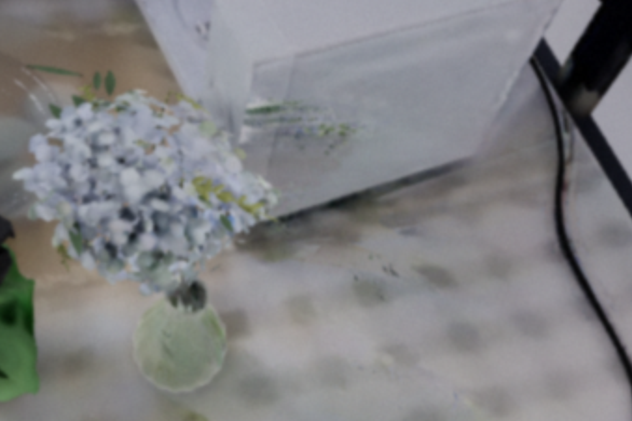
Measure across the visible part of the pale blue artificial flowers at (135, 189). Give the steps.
Physical size ≈ 17.0 cm
Opposite edges: (48, 106), (208, 258)
Size in the image = √((208 − 48)² + (258 − 106)²) = 221 px
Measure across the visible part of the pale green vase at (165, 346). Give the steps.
Physical size ≈ 8.6 cm
Opposite edges: (134, 360), (222, 322)
Size in the image = √((222 − 134)² + (360 − 322)²) = 96 px
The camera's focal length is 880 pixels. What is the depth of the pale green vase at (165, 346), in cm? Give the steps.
Distance = focal length × physical size ÷ size in the image = 880 × 8.6 ÷ 96 = 78.8 cm
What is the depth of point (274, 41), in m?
0.69
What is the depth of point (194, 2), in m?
1.01
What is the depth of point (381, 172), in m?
0.92
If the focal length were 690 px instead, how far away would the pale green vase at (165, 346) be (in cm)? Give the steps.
Distance = focal length × physical size ÷ size in the image = 690 × 8.6 ÷ 96 = 61.8 cm
